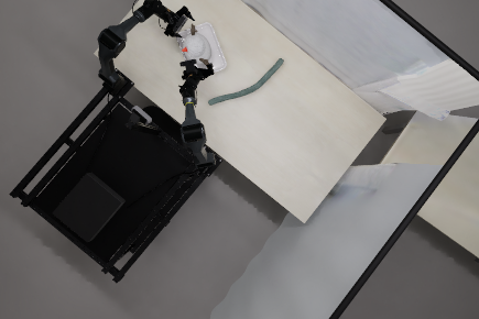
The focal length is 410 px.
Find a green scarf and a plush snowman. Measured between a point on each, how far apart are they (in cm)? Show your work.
Green scarf: at (278, 65), depth ≈ 214.6 cm
Plush snowman: at (195, 50), depth ≈ 196.1 cm
Difference in the image plane ≈ 40.7 cm
Depth difference = 214.6 − 196.1 = 18.5 cm
Straight-line distance = √(difference in the image plane² + depth difference²) = √(40.7² + 18.5²) = 44.7 cm
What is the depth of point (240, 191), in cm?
286.9
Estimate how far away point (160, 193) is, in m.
2.11
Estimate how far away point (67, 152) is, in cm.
207.7
